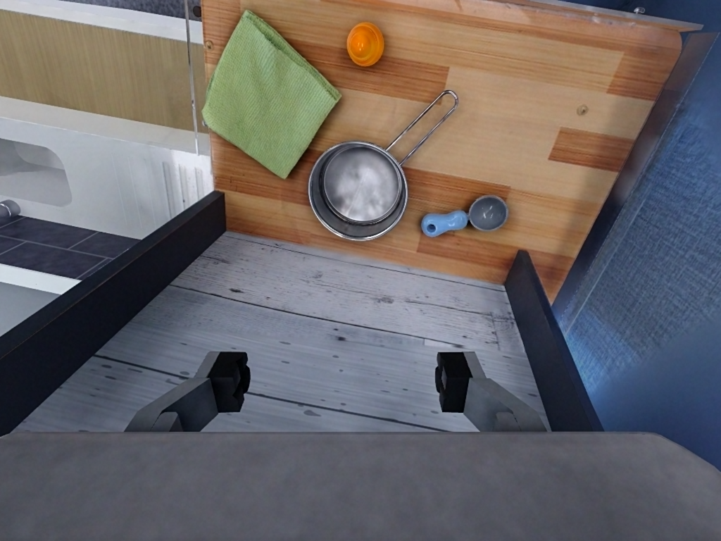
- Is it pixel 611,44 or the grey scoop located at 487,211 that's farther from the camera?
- The grey scoop located at 487,211 is the more distant one.
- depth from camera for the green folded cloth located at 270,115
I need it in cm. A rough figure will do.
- The depth is 35 cm.
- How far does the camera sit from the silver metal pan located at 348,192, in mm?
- That's 388 mm.
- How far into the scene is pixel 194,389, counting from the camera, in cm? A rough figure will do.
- Approximately 13 cm.
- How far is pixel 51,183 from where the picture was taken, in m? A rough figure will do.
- 0.50 m, roughly.
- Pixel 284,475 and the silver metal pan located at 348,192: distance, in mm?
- That's roughly 324 mm.
